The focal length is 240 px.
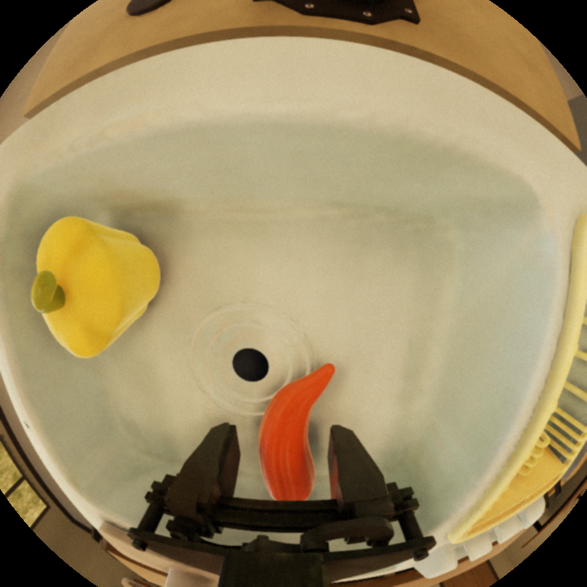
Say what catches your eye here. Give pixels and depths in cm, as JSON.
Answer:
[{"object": "yellow bell pepper", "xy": [77, 268], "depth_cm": 5.4}, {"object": "yellow dish rack", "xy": [529, 434], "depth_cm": 5.0}, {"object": "red chili pepper", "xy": [293, 458], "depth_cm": 9.0}]

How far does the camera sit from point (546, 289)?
0.156ft

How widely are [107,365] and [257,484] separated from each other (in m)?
0.12

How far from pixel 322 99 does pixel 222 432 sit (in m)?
0.12

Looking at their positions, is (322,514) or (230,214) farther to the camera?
(230,214)

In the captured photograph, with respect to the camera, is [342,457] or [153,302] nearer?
[342,457]

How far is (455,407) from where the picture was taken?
0.288ft

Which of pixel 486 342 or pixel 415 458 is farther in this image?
pixel 415 458

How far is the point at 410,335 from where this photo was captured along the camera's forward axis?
0.11 metres

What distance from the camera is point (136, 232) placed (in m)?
0.10

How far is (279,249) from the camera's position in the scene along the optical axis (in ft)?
0.33

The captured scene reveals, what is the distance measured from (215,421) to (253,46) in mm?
154

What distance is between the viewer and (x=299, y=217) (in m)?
0.10

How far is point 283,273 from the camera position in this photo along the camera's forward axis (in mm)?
102

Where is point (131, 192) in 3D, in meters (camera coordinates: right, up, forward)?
(-0.065, 0.040, 0.076)

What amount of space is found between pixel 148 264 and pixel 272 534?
14.5 cm

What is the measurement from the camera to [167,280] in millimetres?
102

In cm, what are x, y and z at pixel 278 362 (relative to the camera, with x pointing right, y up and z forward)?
(-0.7, -3.3, 11.1)
